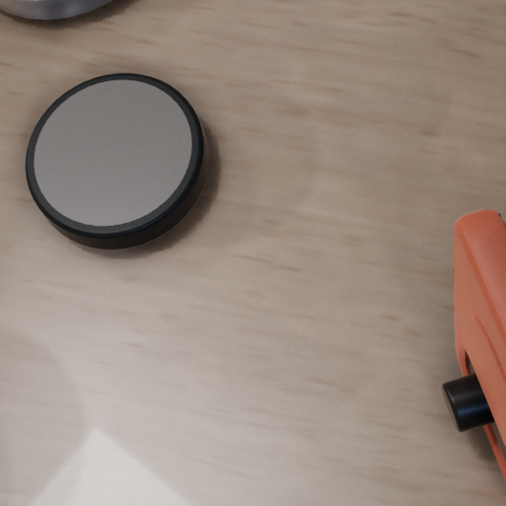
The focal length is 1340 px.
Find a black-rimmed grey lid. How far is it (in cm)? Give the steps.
Position in the image: (104, 147)
Endpoints: (41, 212), (194, 110)
Span in pixels = √((194 - 41)² + (212 - 110)²) = 184 px
Actual span ≈ 4.9 cm
Depth = focal length × actual span / span in pixels = 1340 × 4.9 / 184 = 35.7 cm
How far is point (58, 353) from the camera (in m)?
0.35
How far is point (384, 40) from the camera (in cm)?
36.9
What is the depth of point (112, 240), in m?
0.35
